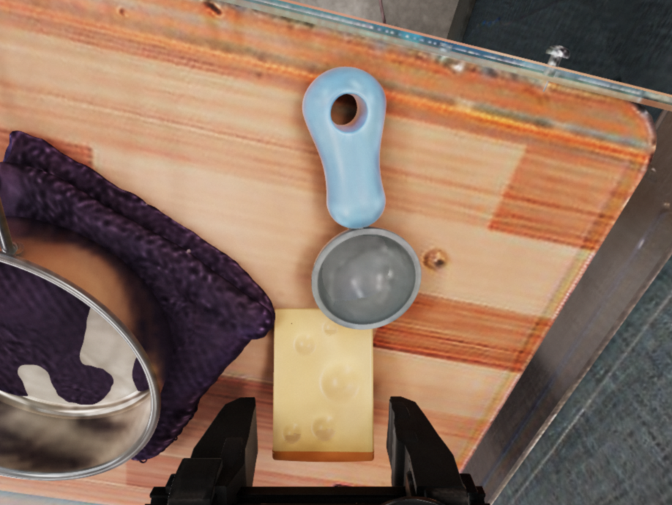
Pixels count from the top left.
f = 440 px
> Figure out the depth difference between the cheese block at (326,354) and the closer silver metal pan at (135,317)
In inches, please.
1.3 inches.
> I need to know: is the spot at pixel (534,495) nearer the camera than the scoop spoon at (369,262) is? Reply YES or NO.
NO.
> How far back from the lens is the spot at pixel (77,481) in inches?
8.9 inches.
> distance camera the spot at pixel (266,436)
In inches, please.
8.2 inches.
